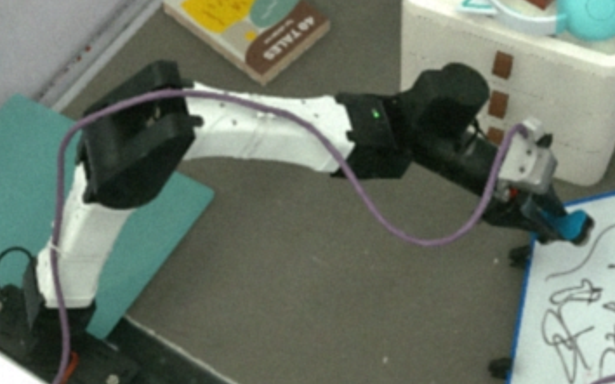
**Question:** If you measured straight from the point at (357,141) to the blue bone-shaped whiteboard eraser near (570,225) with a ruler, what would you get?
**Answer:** Taking depth into account, the point at (357,141) and the blue bone-shaped whiteboard eraser near (570,225) are 0.28 meters apart.

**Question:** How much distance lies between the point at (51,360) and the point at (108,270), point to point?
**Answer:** The actual distance between the point at (51,360) and the point at (108,270) is close to 0.16 meters.

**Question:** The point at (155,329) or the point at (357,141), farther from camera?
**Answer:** Between the point at (155,329) and the point at (357,141), the more distant from the lens is the point at (155,329).

